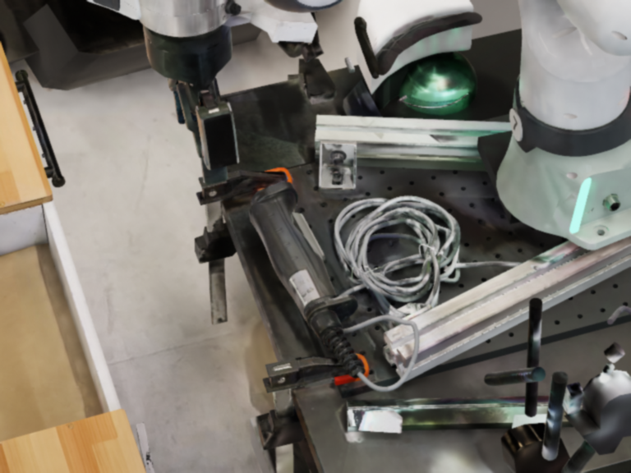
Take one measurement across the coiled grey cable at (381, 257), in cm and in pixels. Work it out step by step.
Actual size ≈ 12.6 cm
Endpoints: (338, 257), (458, 257)
Size in the image = 458 − 338 = 120 px
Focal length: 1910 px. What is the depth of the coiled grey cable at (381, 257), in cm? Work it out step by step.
Distance = focal length × actual size / size in the image = 1910 × 12.6 / 120 = 200.6 cm
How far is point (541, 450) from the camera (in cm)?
180.7
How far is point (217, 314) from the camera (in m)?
2.236
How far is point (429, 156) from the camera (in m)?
2.105
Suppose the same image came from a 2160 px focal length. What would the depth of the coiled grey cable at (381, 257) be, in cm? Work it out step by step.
Distance = focal length × actual size / size in the image = 2160 × 12.6 / 120 = 226.8 cm
